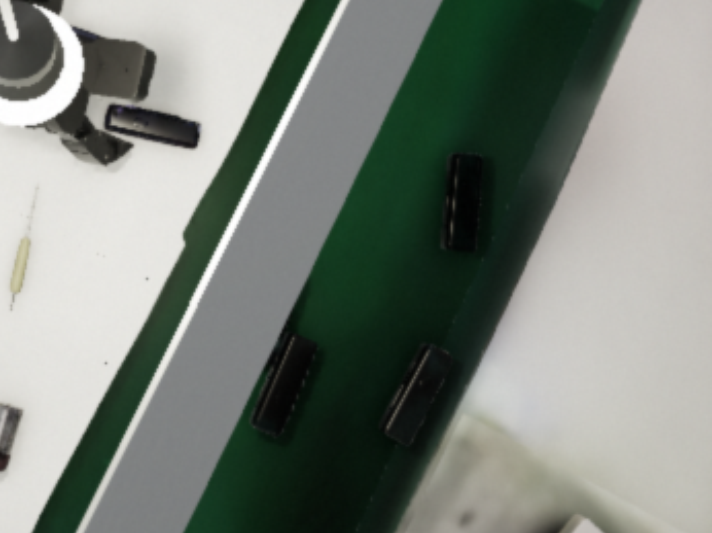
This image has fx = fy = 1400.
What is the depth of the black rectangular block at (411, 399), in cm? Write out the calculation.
Physical size ≈ 9.6 cm
Edge pixels: (392, 437), (439, 348)
Size in the image = √((439 − 392)² + (437 − 348)²) = 101 px
Distance from the camera = focal length × physical size ÷ size in the image = 1400 × 9.6 ÷ 101 = 133.1 cm
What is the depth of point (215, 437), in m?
0.474
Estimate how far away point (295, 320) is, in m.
1.368
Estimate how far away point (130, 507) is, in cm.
46.9
